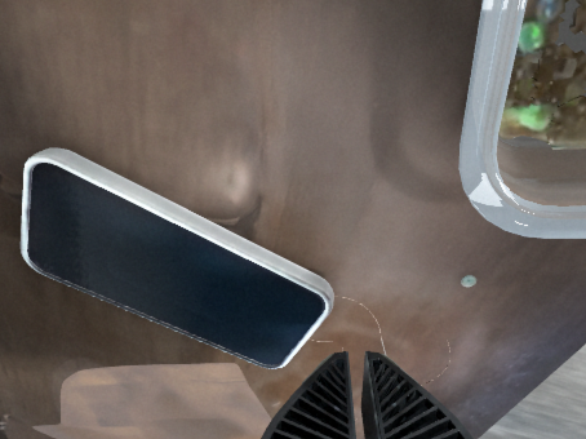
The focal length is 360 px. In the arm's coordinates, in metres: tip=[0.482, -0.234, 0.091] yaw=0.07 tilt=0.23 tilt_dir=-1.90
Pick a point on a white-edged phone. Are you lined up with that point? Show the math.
White-edged phone: pixel (118, 233)
Spot straight below the gripper: (347, 256)
Gap right in the image ≈ -0.113 m
Gap up in the image ≈ 0.015 m
Image right, in the arm's axes = (cos(yaw), sin(yaw)) = (cos(0.07), sin(0.07)) = (0.998, 0.070)
Image up, in the arm's axes = (-sin(yaw), cos(yaw)) = (-0.070, 0.998)
Move = gap right × image right + gap up × image up = -0.113 × (0.998, 0.070) + 0.015 × (-0.070, 0.998) = (-0.114, 0.007) m
Goal = tip + move = (0.482, -0.234) + (-0.114, 0.007) = (0.368, -0.227) m
Length of the move = √((-0.114)² + 0.007²) = 0.114 m
Lined up (within 0.02 m)? 0.114 ≥ 0.02, so no
